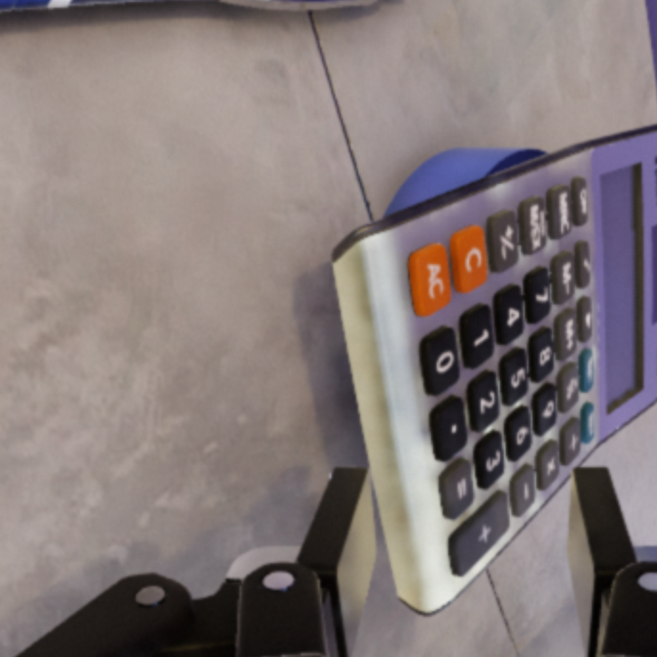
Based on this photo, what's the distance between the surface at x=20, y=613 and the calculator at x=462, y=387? 10.9cm
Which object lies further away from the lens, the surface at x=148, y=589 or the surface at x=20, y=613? the surface at x=20, y=613
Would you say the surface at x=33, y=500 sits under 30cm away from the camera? yes
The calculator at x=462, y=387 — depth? 16.4cm
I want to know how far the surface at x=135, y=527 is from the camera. 14.9cm
